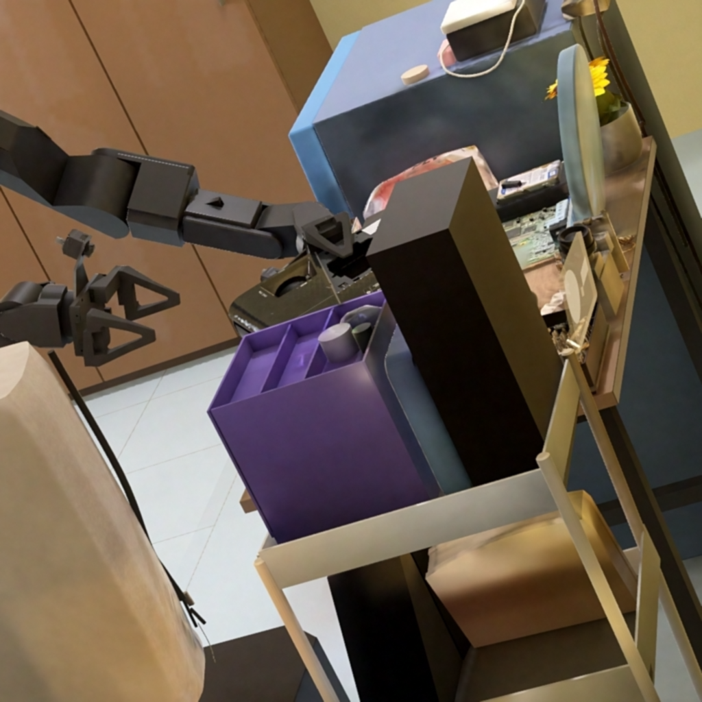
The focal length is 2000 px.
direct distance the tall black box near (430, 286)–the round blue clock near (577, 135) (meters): 0.69
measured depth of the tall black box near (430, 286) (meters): 1.99
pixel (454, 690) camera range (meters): 2.27
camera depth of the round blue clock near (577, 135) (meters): 2.61
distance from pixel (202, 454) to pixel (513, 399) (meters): 2.67
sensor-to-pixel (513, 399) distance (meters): 2.03
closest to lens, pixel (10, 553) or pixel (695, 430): pixel (10, 553)
